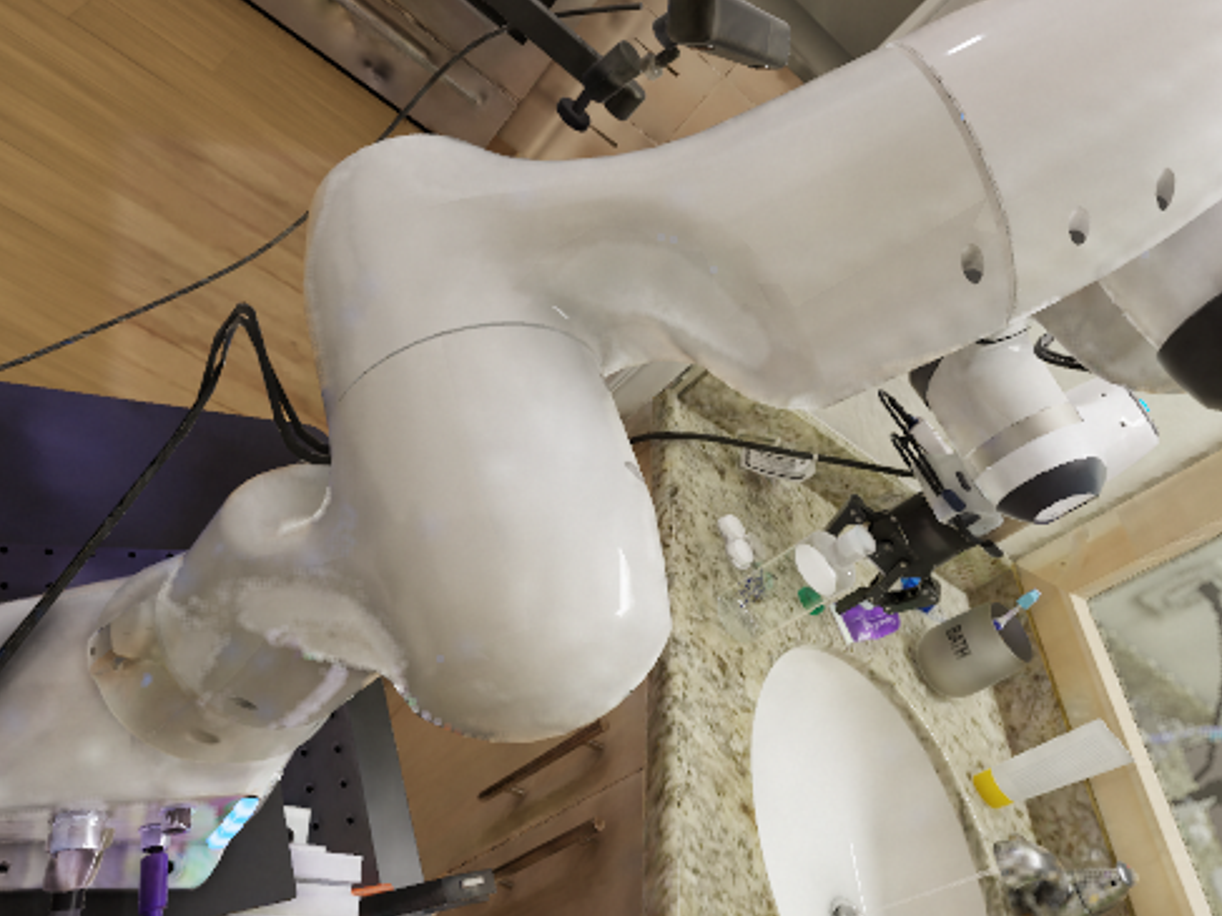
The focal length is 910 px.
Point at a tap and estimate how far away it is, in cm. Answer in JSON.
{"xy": [1062, 914], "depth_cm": 90.3}
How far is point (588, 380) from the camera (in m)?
0.331
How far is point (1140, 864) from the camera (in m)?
0.932
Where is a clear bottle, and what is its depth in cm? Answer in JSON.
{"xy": [791, 573], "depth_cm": 81.5}
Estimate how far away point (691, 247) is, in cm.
30.0
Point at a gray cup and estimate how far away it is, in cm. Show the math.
Location: (969, 643)
Edges: (923, 675), (1021, 626)
Size in pixels = √((1021 - 923)² + (675 - 626)²) = 110 px
Real size ≈ 12.7 cm
Distance from the camera = focal length · real size / size in pixels = 910 · 12.7 / 110 = 105.1 cm
